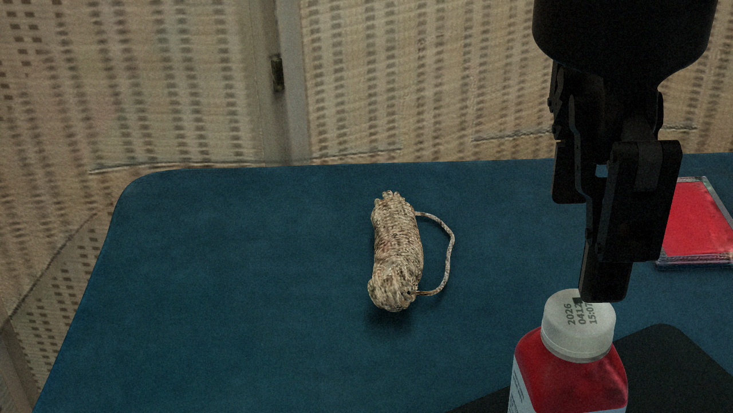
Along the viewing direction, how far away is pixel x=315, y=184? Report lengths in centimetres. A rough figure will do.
90 centimetres
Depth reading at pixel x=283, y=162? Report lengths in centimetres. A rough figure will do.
95 centimetres
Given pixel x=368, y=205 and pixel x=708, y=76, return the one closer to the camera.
Pixel x=368, y=205
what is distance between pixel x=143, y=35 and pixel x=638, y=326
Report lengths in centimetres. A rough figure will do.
58 centimetres
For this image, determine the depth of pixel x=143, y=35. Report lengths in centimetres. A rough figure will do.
88 centimetres
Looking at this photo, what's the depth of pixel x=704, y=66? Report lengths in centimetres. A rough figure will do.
107 centimetres
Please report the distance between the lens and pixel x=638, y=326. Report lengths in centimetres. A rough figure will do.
71 centimetres
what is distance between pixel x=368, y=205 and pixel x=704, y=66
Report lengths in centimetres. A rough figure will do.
52 centimetres
